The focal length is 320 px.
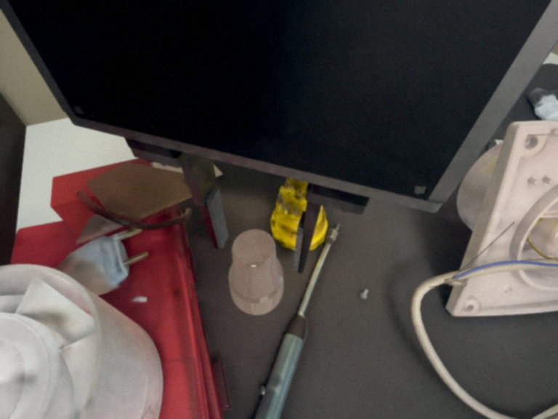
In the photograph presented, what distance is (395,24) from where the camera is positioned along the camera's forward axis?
74 millimetres

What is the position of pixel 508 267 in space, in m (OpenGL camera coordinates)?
(0.150, -0.038, -0.207)

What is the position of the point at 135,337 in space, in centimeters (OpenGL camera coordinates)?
(-7.4, -6.6, -16.3)

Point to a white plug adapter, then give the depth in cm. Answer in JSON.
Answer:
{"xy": [106, 253], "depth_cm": 20.4}

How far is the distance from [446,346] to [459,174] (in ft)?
0.651

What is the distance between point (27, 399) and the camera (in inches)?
4.54

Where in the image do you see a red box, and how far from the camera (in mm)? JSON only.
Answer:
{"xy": [141, 198], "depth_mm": 219}

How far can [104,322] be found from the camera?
0.419 ft

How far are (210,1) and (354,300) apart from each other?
0.238 meters

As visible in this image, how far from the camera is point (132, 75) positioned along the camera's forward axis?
110 millimetres

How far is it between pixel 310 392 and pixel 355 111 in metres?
0.204

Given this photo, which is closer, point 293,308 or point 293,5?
point 293,5

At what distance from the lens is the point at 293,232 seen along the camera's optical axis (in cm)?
27.6

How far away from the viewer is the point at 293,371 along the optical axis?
0.221 meters

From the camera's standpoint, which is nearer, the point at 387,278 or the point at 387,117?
the point at 387,117

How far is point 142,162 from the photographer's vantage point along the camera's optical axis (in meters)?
0.242

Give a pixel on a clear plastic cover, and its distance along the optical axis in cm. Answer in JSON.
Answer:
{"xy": [251, 297], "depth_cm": 23.6}

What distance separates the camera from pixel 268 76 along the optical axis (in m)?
0.094

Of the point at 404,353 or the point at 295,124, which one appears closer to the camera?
the point at 295,124

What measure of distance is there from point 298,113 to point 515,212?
0.186 meters
